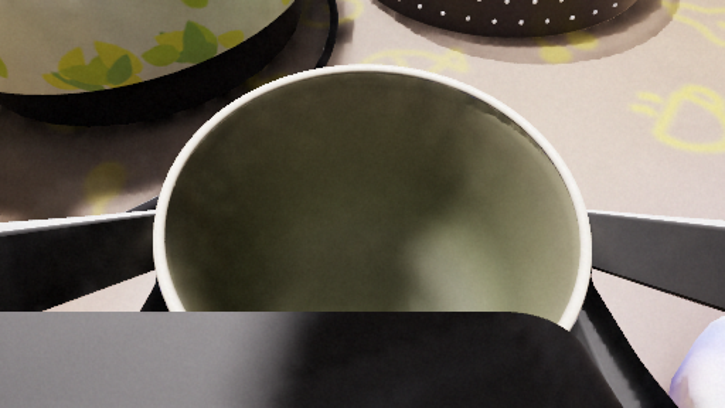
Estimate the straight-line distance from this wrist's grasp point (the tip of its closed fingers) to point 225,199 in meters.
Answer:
0.03

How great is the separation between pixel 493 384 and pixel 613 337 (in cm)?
7.7

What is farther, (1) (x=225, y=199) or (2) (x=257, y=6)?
(2) (x=257, y=6)

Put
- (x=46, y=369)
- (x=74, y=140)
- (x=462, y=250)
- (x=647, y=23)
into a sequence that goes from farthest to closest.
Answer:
(x=647, y=23) → (x=74, y=140) → (x=462, y=250) → (x=46, y=369)

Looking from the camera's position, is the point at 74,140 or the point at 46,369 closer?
the point at 46,369

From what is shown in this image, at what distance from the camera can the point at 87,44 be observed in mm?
200

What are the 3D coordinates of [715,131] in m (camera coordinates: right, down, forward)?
(0.192, -0.040, 0.257)

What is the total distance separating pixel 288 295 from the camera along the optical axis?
0.15 meters

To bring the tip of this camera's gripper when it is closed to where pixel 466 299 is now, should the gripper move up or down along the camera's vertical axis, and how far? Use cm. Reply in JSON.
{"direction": "down", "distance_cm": 2.1}

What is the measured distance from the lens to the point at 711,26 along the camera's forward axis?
1.020 ft

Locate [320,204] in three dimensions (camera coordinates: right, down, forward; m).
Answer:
(-0.012, 0.000, 0.137)

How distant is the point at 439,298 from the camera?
15.0 centimetres

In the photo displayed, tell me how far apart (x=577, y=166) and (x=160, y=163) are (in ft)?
0.72

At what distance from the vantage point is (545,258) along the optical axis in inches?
3.75

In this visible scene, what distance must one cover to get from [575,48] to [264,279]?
26.2 centimetres

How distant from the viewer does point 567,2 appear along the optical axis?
11.35 inches

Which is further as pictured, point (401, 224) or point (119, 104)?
point (119, 104)

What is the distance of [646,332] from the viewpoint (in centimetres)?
19.3

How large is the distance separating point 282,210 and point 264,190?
0.47 inches

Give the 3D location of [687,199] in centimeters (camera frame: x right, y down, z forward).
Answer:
(15.9, -0.2, 23.1)

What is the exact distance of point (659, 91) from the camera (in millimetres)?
276

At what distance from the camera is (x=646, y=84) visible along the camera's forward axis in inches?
11.03

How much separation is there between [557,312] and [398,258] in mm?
78

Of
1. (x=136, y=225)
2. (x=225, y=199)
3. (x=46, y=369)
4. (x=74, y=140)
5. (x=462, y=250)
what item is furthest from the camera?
(x=74, y=140)

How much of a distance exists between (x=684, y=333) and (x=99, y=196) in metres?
0.28

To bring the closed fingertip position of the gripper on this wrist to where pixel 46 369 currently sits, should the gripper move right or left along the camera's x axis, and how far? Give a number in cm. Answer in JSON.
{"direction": "left", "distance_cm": 1.7}

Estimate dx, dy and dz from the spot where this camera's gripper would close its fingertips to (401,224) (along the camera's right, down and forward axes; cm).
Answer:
(1.0, -0.1, 3.7)
